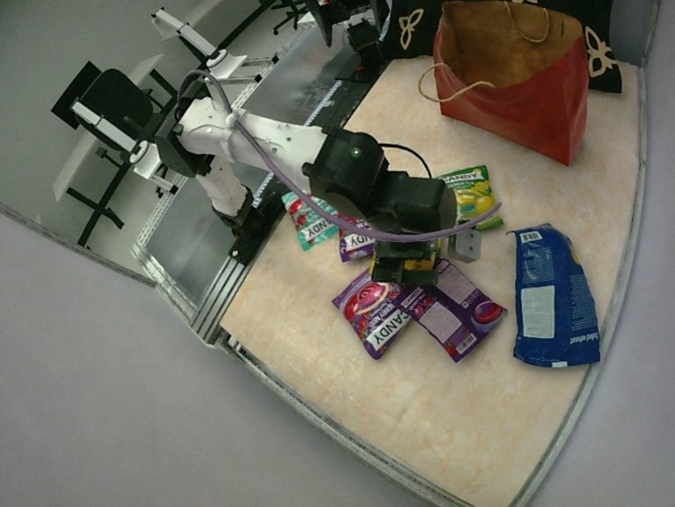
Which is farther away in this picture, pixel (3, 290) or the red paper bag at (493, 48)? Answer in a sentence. I'd go with the red paper bag at (493, 48).
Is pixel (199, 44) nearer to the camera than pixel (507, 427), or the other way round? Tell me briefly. Pixel (507, 427), I think.
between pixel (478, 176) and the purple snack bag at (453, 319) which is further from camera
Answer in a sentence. It's pixel (478, 176).
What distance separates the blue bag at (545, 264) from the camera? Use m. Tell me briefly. Around 0.436 metres.
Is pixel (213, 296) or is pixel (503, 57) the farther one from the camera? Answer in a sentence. Pixel (213, 296) is deeper.
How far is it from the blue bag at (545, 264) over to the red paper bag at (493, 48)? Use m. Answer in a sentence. They're about 0.472 metres apart.
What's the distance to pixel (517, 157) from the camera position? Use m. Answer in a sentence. The depth is 0.594 metres.
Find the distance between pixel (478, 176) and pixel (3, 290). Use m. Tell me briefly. approx 0.845 metres
